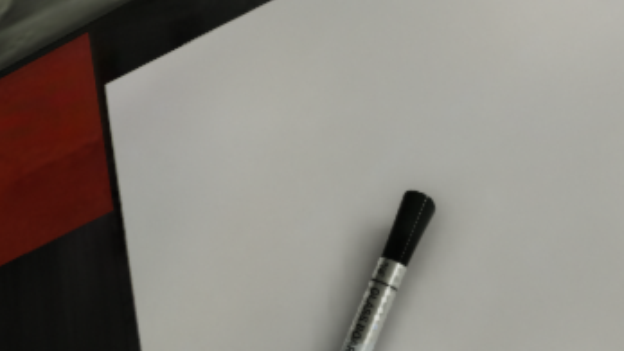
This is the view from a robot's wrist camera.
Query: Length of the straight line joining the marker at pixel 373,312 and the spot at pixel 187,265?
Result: 13.7cm
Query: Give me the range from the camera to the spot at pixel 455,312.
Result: 29.3cm
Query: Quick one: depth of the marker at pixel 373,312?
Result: 29.4cm
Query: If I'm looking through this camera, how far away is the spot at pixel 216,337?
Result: 34.6cm
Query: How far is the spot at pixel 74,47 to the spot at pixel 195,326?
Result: 161.4cm
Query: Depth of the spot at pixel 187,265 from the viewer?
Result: 37.8cm
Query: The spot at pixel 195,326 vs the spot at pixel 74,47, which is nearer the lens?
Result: the spot at pixel 195,326
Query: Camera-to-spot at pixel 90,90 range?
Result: 168.4cm
